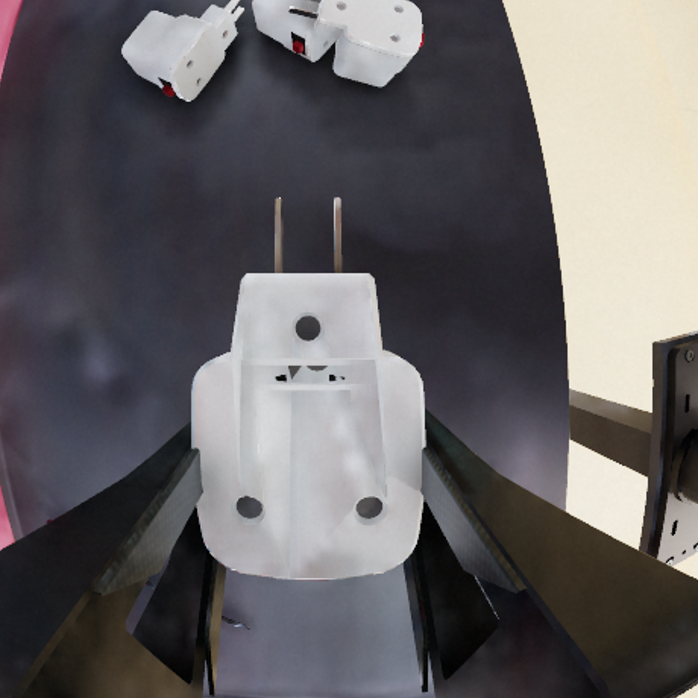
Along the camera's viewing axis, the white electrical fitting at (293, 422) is 8 centimetres out.
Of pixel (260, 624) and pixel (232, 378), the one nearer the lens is pixel (232, 378).
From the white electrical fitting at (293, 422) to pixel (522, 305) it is 22 centimetres.
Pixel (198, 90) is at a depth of 23 centimetres.
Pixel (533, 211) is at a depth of 26 centimetres.
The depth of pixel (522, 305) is 27 centimetres.
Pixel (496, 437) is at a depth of 27 centimetres.
